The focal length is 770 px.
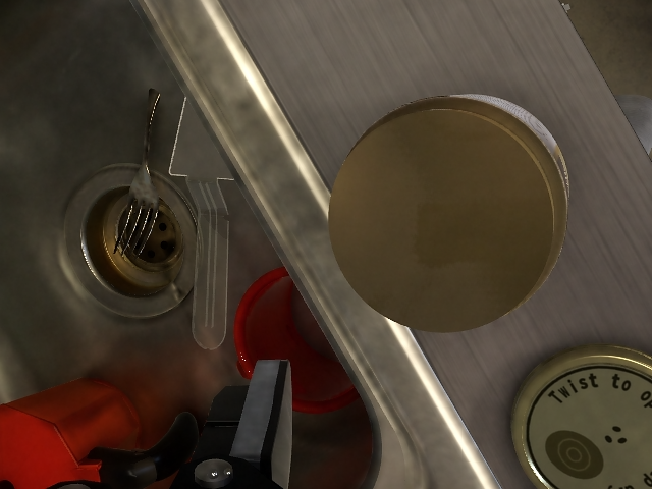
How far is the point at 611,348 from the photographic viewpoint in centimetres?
30.0

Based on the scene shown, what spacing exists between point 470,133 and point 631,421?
15.0cm

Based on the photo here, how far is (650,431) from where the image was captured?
29.7 centimetres

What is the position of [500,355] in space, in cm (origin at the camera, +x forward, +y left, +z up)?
(31.7, -7.2, -4.6)

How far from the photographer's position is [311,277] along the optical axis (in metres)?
0.34

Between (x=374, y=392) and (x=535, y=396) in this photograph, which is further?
(x=374, y=392)

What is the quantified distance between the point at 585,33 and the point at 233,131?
0.95 metres

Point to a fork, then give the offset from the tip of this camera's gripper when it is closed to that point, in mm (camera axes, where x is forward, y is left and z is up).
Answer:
(142, 182), offset (386, 167, 73)

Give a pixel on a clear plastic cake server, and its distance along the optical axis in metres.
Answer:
(208,287), 0.551 metres

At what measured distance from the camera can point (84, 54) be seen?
0.55 m

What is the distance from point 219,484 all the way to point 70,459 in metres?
0.44

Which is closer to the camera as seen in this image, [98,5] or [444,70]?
[444,70]

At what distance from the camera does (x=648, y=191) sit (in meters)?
0.29

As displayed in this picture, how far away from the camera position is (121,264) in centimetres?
60.7

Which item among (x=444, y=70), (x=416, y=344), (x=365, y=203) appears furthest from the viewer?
(x=416, y=344)

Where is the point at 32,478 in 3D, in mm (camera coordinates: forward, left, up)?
(507, 194, -154)

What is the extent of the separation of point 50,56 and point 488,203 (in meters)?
0.43

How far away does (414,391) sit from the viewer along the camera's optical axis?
0.33 m

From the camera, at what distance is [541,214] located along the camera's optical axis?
0.22m
